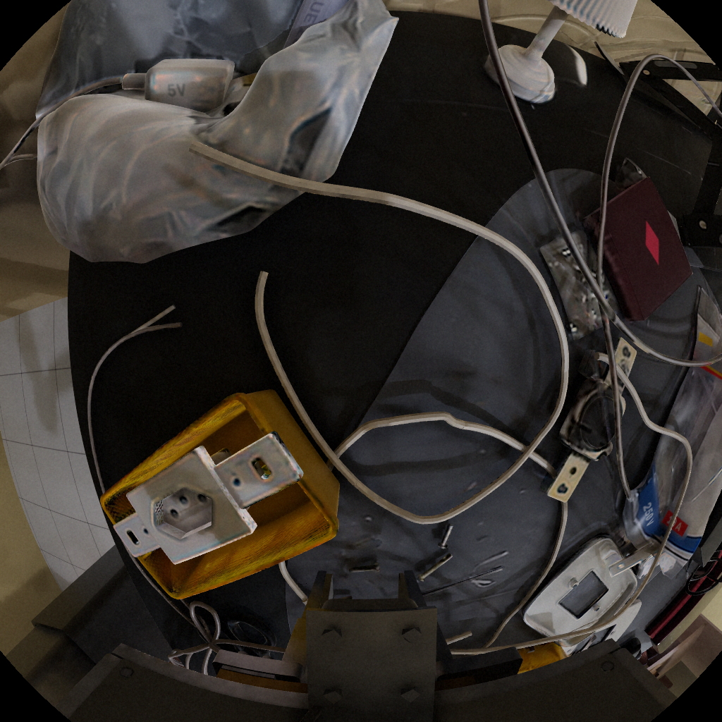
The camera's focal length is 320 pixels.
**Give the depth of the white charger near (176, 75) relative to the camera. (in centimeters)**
The depth of the white charger near (176, 75) is 8.3 cm.

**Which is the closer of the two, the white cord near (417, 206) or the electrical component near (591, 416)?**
Checking the white cord near (417, 206) against the electrical component near (591, 416), the one with less depth is the white cord.

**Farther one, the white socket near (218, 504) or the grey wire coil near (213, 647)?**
Looking at the white socket near (218, 504) and the grey wire coil near (213, 647), the one further back is the grey wire coil.

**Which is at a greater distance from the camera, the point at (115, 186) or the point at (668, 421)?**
Looking at the point at (115, 186) and the point at (668, 421), the one further back is the point at (668, 421).

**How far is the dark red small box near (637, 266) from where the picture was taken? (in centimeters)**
The distance between the lens and the dark red small box near (637, 266) is 12.4 cm.

